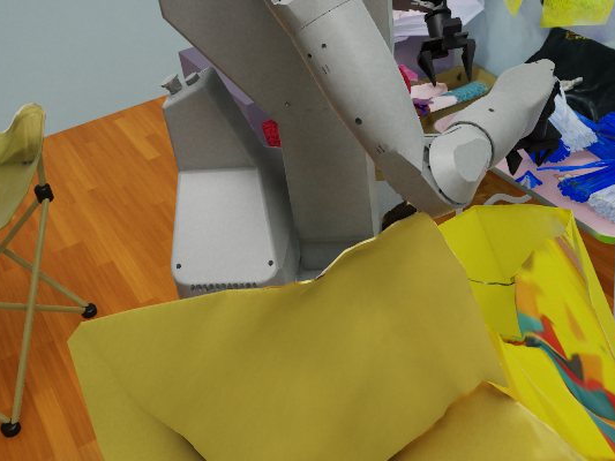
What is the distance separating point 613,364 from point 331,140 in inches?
25.60

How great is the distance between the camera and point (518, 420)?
0.990 m

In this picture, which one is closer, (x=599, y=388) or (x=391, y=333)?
(x=391, y=333)

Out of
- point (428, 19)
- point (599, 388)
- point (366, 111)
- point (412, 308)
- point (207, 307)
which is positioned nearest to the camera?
point (207, 307)

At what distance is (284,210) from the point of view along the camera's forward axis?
5.293 ft

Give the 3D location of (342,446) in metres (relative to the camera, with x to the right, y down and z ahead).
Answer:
(0.046, 0.291, 1.067)

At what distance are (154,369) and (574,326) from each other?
830 millimetres

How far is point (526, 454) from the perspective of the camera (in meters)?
0.970

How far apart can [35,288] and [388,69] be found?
1.043 m

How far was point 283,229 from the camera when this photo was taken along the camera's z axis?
157.4 centimetres

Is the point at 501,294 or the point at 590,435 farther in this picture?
the point at 501,294

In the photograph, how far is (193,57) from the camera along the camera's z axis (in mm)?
2381

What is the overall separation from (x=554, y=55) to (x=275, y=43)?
2.877ft

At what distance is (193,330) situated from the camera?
0.968 metres

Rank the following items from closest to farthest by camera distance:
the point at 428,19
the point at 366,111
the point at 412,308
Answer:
the point at 412,308 < the point at 366,111 < the point at 428,19

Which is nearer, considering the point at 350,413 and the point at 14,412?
the point at 350,413

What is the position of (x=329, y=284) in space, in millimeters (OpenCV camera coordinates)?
(28, 70, 1031)

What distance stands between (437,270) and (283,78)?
1.752ft

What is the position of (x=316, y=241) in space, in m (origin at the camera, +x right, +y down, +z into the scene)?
(0.019, 0.022, 1.610)

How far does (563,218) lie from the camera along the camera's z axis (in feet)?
4.857

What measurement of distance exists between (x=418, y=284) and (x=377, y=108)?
0.255 meters

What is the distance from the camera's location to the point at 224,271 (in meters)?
1.502

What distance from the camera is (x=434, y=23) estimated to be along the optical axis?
5.849 feet
